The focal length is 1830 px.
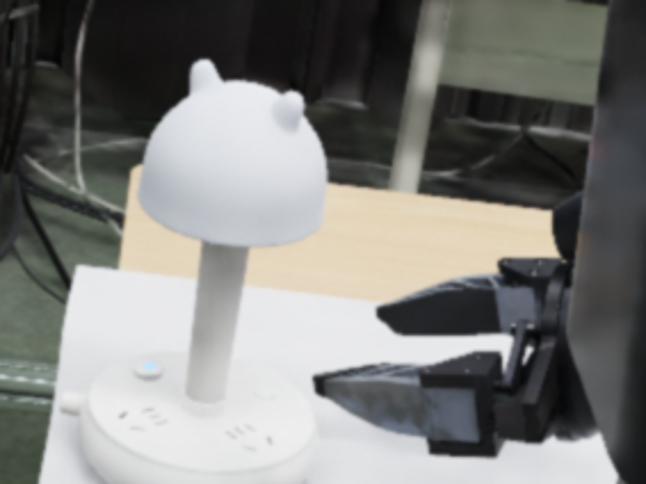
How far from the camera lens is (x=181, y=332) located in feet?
3.404

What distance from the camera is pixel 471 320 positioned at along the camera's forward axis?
0.888 metres

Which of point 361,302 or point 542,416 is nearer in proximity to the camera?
point 542,416

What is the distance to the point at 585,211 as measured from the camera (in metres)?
0.456

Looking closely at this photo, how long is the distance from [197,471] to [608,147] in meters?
0.463

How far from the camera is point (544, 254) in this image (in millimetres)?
1265

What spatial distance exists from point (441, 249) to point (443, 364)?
0.465 metres

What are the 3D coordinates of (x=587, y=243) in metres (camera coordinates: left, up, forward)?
(-0.065, 0.000, 0.452)

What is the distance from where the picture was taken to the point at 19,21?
2553mm

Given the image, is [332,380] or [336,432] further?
[336,432]

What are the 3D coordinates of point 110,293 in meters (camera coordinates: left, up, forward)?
(0.124, -0.030, 1.066)

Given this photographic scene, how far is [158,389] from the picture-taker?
0.918m

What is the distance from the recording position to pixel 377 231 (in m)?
1.257

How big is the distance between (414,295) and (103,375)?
0.163 meters

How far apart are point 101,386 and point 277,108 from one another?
0.600 feet

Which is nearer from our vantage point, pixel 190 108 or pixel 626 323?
pixel 626 323

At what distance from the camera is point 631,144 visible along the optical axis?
411 millimetres
